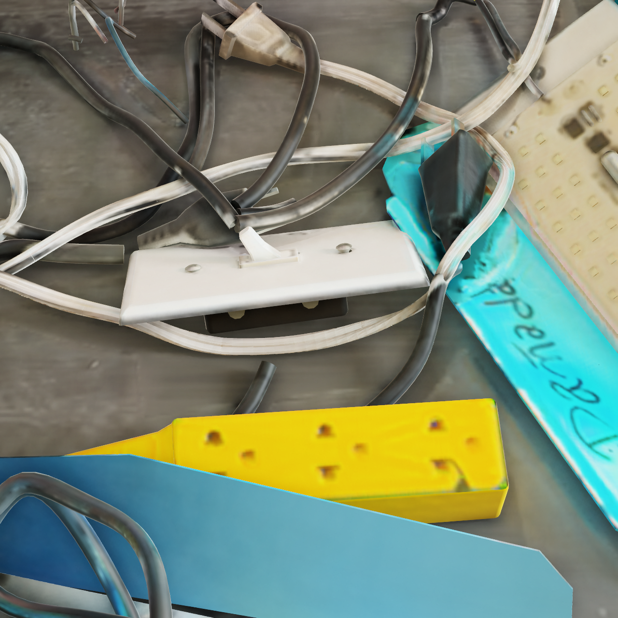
Prompt: Estimate depth: the white cord near [170, 334].
Response: 571 mm

Prompt: What's the depth to point [330, 69]?
Response: 651 mm

Prompt: Guess how far the black plug near [461, 188] is from the lens.
Response: 574 mm

Prompt: Estimate the camera's range to the white switch plate near [254, 298].
Response: 538 mm

Prompt: Looking at this photo, what's the depth of point [611, 231]?
Response: 580 mm

Prompt: Point [161, 337] — depth?
Response: 571 mm

Prompt: Taking 1000 mm as the threshold, is point [392, 254] beyond it from the camera? Write 1 for yes and 0 for no.
Response: 0

Prompt: Say the depth of point [480, 104].
Response: 608 mm

